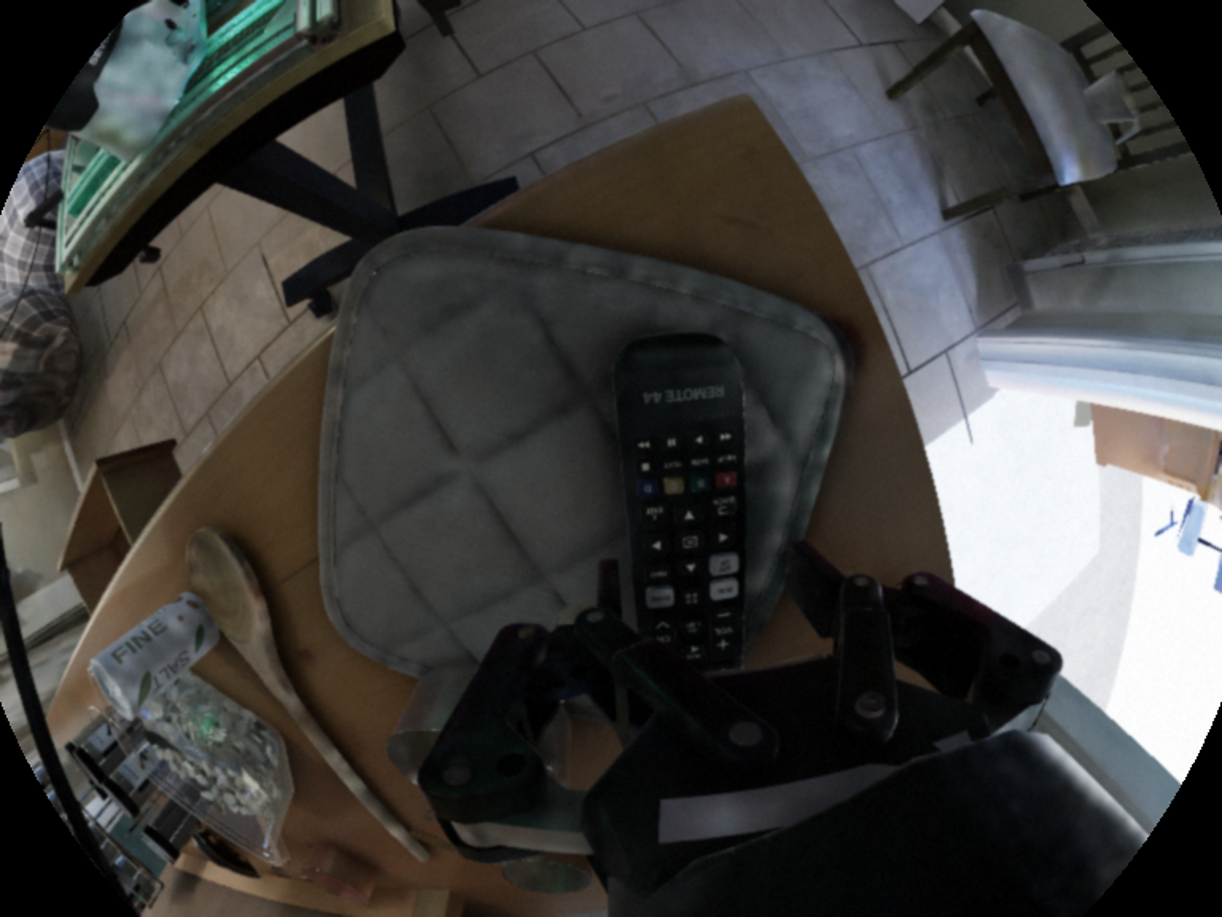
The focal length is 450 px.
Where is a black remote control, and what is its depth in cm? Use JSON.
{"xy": [684, 464], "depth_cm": 14.6}
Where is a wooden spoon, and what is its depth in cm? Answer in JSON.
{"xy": [239, 588], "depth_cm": 18.5}
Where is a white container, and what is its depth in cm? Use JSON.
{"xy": [172, 650], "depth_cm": 15.6}
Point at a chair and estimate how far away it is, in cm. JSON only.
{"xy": [1039, 179], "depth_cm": 54.6}
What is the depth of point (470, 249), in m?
0.15
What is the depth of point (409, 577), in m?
0.18
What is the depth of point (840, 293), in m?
0.17
